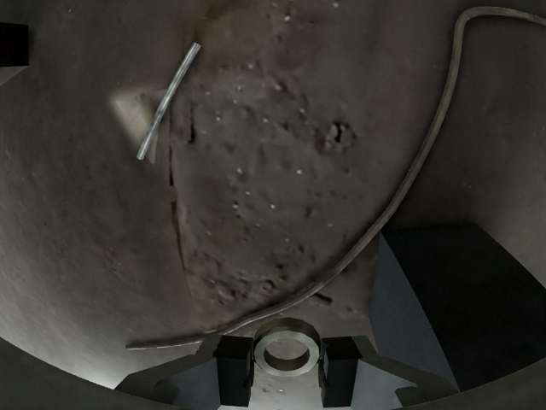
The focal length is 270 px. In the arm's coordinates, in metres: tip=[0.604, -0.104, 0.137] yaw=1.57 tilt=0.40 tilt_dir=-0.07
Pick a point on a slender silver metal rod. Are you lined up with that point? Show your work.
Slender silver metal rod: at (193, 49)
Spot straight below the gripper: (293, 174)
Offset right in the picture ≈ -0.100 m
Offset up in the picture ≈ 0.136 m
Picture right, in the arm's axes = (cos(yaw), sin(yaw)) = (cos(1.57), sin(1.57)) = (0.001, 1.000)
Picture up, in the arm's axes = (-sin(yaw), cos(yaw)) = (-1.000, 0.001)
Move = offset right × picture right + offset up × picture up = -0.100 × (0.001, 1.000) + 0.136 × (-1.000, 0.001) = (-0.136, -0.100) m
Target = tip + move = (0.604, -0.104) + (-0.136, -0.100) = (0.468, -0.204) m
Length of the move = √((-0.136)² + (-0.100)²) = 0.169 m
Lined up (within 0.02 m)? 0.169 ≥ 0.02, so no
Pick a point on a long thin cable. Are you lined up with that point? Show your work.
Long thin cable: at (362, 243)
Spot straight below the gripper: (293, 174)
Offset right in the picture ≈ 0.081 m
Offset up in the picture ≈ -0.075 m
Picture right, in the arm's axes = (cos(yaw), sin(yaw)) = (cos(1.57), sin(1.57)) = (0.001, 1.000)
Picture up, in the arm's axes = (-sin(yaw), cos(yaw)) = (-1.000, 0.001)
Move = offset right × picture right + offset up × picture up = 0.081 × (0.001, 1.000) + (-0.075) × (-1.000, 0.001) = (0.075, 0.081) m
Target = tip + move = (0.604, -0.104) + (0.075, 0.081) = (0.679, -0.023) m
Length of the move = √(0.075² + 0.081²) = 0.110 m
Lined up (within 0.02 m)? 0.110 ≥ 0.02, so no
